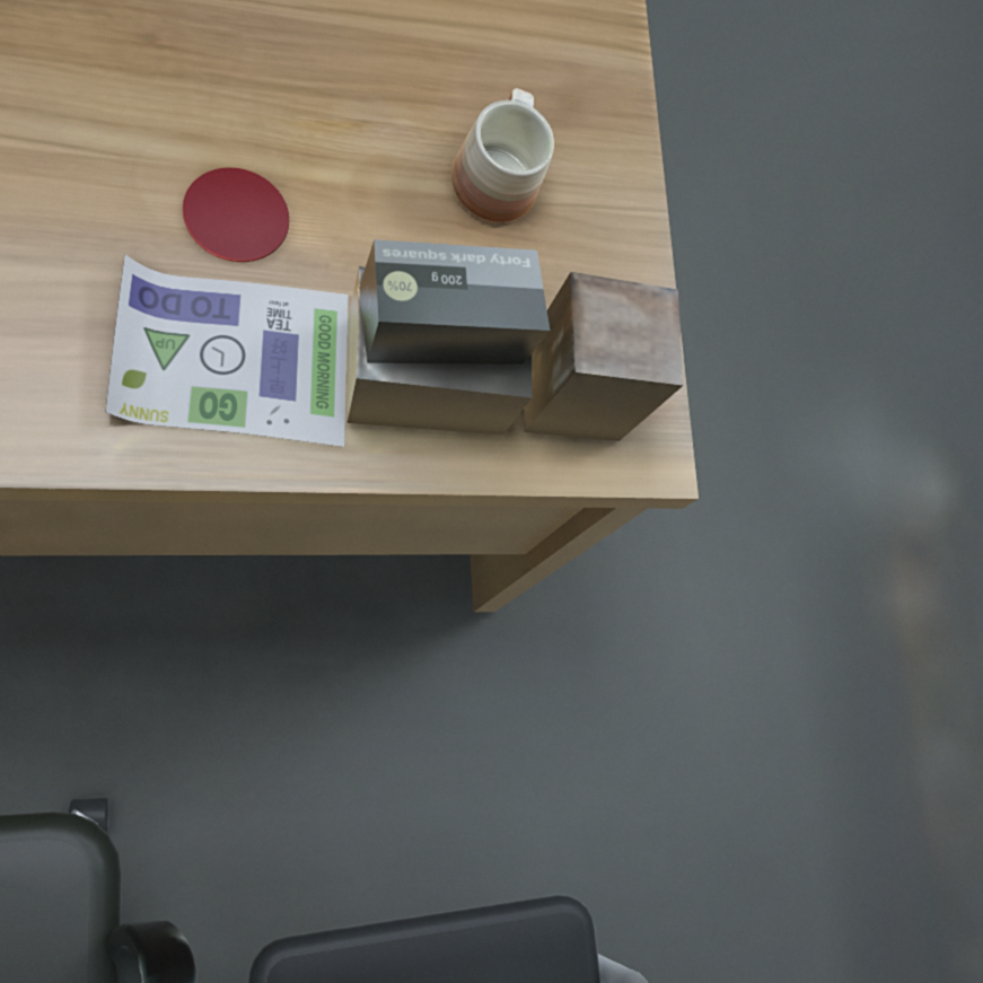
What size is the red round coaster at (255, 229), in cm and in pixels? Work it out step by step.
True size ≈ 8.8 cm
Endpoints: (182, 214), (288, 214)
Size in the image = 288 - 182 = 106 px
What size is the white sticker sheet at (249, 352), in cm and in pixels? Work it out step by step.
True size ≈ 18.6 cm
Endpoints: (114, 336), (346, 365)
Size in the image = √((346 - 114)² + (365 - 336)²) = 234 px
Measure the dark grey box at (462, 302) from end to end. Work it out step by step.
True size ≈ 14.3 cm
Endpoints: (360, 301), (546, 303)
Size in the image = √((546 - 360)² + (303 - 301)²) = 186 px
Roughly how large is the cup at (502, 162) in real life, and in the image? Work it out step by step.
True size ≈ 11.2 cm
Endpoints: (476, 216), (533, 102)
Size in the image = √((533 - 476)² + (216 - 102)²) = 127 px
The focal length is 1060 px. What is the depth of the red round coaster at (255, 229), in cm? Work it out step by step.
Distance = focal length × true size / size in the image = 1060 × 8.8 / 106 = 88.0 cm
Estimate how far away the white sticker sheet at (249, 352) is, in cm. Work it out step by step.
Distance = focal length × true size / size in the image = 1060 × 18.6 / 234 = 84.3 cm
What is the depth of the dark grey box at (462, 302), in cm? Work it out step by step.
Distance = focal length × true size / size in the image = 1060 × 14.3 / 186 = 81.5 cm
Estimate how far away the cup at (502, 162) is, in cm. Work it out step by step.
Distance = focal length × true size / size in the image = 1060 × 11.2 / 127 = 93.5 cm
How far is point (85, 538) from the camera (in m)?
1.156
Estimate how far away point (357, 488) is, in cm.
90.7
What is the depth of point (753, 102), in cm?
208.4
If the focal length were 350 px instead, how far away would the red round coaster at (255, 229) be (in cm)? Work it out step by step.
Distance = focal length × true size / size in the image = 350 × 8.8 / 106 = 29.1 cm
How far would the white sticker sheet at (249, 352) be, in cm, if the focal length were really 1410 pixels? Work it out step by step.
Distance = focal length × true size / size in the image = 1410 × 18.6 / 234 = 112.1 cm
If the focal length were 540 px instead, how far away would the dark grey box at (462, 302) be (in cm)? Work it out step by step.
Distance = focal length × true size / size in the image = 540 × 14.3 / 186 = 41.5 cm
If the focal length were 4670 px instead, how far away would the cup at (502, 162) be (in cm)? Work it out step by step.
Distance = focal length × true size / size in the image = 4670 × 11.2 / 127 = 411.8 cm
